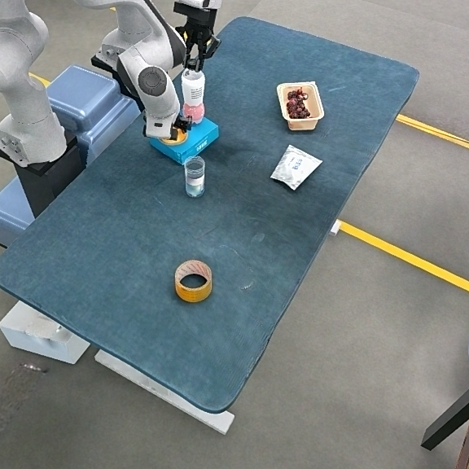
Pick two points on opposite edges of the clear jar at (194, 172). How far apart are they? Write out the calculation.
True span ≈ 11.7 cm
Edge pixels: (194, 156), (194, 196)
Span in pixels = 196 − 156 = 40 px
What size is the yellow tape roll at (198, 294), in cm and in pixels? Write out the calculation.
True span ≈ 10.5 cm
Edge pixels: (193, 259), (193, 302)
Span in pixels = 302 − 259 = 43 px
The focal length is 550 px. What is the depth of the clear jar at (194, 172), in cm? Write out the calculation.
Distance = focal length × true span ÷ span in pixels = 550 × 11.7 ÷ 40 = 160.9 cm
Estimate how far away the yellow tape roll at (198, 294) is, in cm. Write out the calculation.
Distance = focal length × true span ÷ span in pixels = 550 × 10.5 ÷ 43 = 134.3 cm
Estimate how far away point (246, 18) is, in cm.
214.2
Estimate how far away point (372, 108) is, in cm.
184.0
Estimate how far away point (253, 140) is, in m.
1.735
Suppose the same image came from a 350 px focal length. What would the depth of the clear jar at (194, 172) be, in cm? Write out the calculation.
Distance = focal length × true span ÷ span in pixels = 350 × 11.7 ÷ 40 = 102.4 cm
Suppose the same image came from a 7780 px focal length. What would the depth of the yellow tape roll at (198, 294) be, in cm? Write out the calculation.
Distance = focal length × true span ÷ span in pixels = 7780 × 10.5 ÷ 43 = 1899.8 cm
